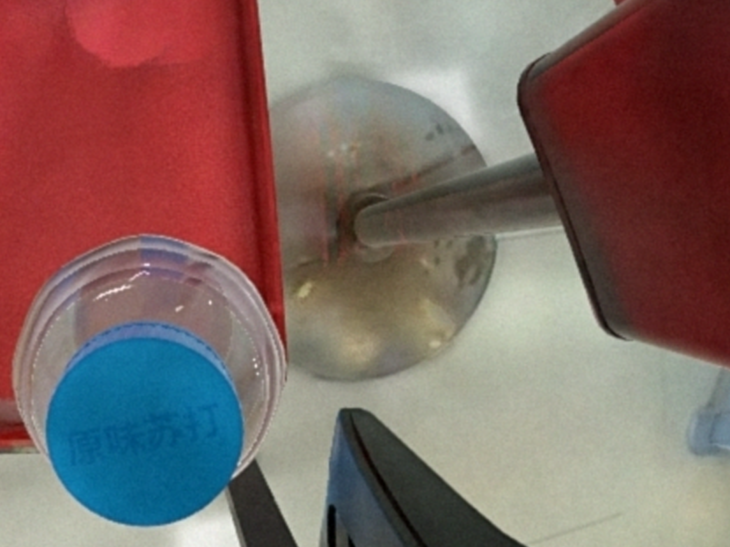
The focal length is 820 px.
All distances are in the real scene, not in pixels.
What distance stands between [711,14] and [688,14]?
10 millimetres

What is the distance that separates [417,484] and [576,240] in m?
0.28

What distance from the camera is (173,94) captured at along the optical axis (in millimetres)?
313

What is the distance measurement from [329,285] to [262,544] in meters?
0.38

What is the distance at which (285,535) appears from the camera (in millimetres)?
703

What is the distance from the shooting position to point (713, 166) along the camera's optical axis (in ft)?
0.76

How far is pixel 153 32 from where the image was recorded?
1.019 feet

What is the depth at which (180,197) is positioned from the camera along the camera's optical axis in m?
0.32

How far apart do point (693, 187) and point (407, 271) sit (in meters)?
0.77

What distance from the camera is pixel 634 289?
12.21 inches

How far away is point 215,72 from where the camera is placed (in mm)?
317

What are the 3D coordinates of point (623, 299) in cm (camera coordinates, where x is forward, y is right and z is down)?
(32.2, 10.5, 1.2)

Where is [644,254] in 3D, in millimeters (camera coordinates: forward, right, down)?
(292, 104, -5)

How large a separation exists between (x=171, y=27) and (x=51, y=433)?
0.777 feet

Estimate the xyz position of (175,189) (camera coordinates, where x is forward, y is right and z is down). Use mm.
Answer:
(315, -75, -33)

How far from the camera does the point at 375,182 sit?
1.00 m

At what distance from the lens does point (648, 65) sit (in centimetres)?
24.0

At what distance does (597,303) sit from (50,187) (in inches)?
9.16
